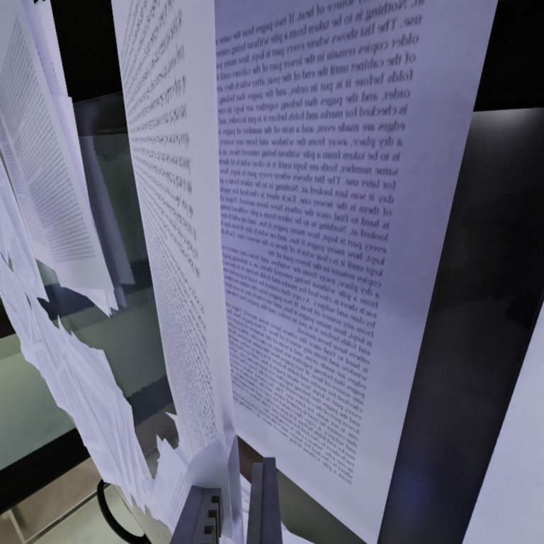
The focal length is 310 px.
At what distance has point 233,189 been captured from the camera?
16.7cm

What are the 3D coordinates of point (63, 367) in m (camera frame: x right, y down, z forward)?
(-0.437, 0.200, 0.651)

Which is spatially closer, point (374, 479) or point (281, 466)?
point (374, 479)

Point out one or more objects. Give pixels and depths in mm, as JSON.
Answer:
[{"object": "white printed sheet", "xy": [185, 217], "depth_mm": 76}, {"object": "black office chair", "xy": [139, 539], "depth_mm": 1274}]

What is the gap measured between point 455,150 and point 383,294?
0.186 feet

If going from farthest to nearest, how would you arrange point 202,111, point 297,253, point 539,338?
point 297,253
point 539,338
point 202,111

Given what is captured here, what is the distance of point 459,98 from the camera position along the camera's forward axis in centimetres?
9.2

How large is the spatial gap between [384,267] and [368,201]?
0.087 ft

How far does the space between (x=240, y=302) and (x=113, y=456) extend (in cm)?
58.2

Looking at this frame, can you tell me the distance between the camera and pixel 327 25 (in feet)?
0.365

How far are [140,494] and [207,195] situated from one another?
670 millimetres

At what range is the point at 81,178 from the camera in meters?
0.296

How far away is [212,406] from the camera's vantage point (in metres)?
0.087

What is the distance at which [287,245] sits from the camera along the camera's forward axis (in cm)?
15.3

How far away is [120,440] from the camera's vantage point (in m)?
0.500

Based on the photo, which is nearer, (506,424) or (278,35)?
(506,424)

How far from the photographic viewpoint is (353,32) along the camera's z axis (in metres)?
0.106

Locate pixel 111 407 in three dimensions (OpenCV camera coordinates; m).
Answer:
(-0.246, 0.208, 0.477)
